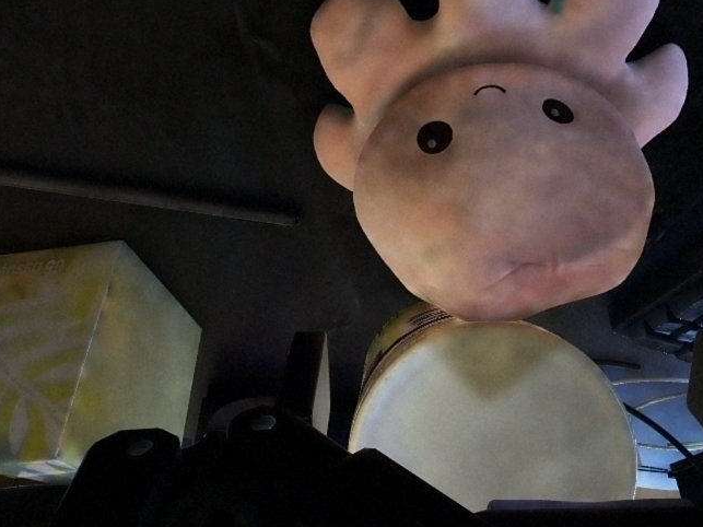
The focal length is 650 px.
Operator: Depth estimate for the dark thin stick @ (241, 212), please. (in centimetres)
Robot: 36.0
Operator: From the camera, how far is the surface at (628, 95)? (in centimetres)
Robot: 24.9
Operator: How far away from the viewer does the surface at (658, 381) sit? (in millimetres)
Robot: 522
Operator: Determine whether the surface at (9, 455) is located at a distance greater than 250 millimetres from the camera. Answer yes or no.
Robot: yes
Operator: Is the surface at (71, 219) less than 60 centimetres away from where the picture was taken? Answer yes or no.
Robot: yes
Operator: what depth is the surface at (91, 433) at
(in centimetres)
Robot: 34.4
